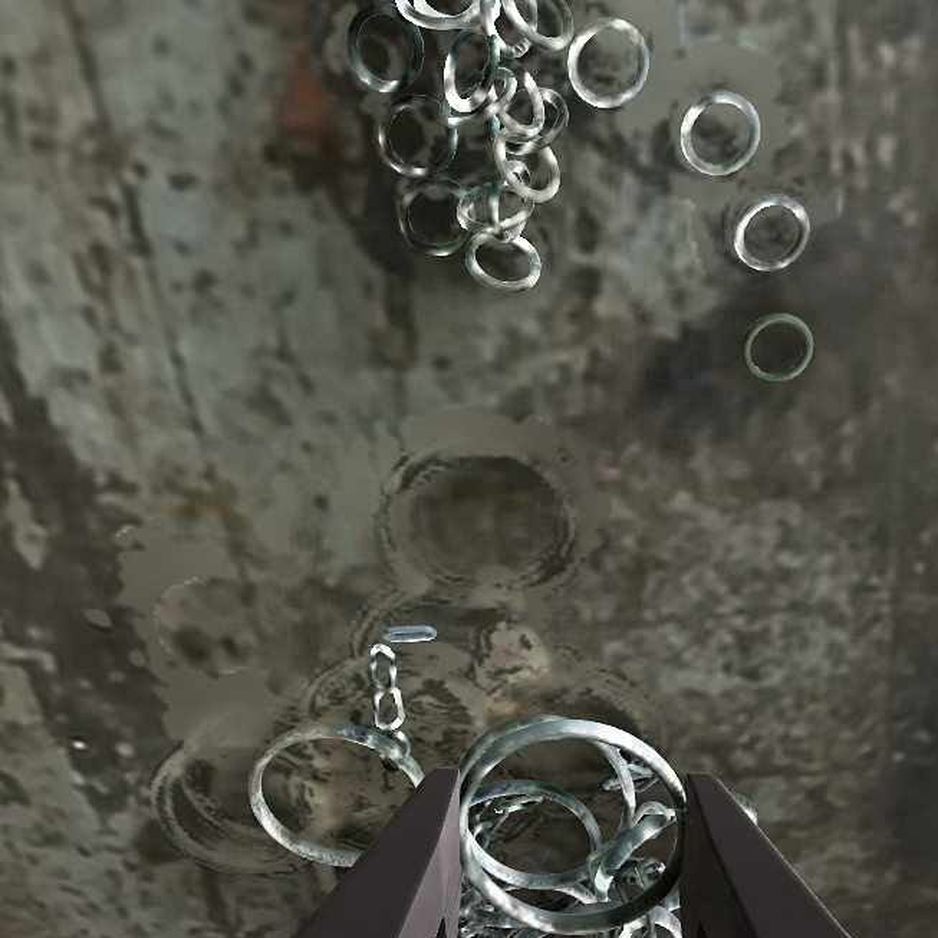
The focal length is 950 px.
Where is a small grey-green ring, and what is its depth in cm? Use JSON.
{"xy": [750, 335], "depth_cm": 11.0}
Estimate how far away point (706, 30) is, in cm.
9.8
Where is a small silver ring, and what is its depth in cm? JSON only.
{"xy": [797, 246], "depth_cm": 10.5}
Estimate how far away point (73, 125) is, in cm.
10.2
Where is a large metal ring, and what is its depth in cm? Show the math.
Location: (522, 911)
Edge pixels: (462, 782), (682, 872)
Size in pixels = √((682 − 462)² + (872 − 782)²) = 238 px
True size ≈ 2.6 cm
Depth = focal length × true size ÷ size in pixels = 950 × 2.6 ÷ 238 = 10.4 cm
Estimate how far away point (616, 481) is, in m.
0.121
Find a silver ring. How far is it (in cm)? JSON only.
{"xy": [254, 790], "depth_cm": 14.0}
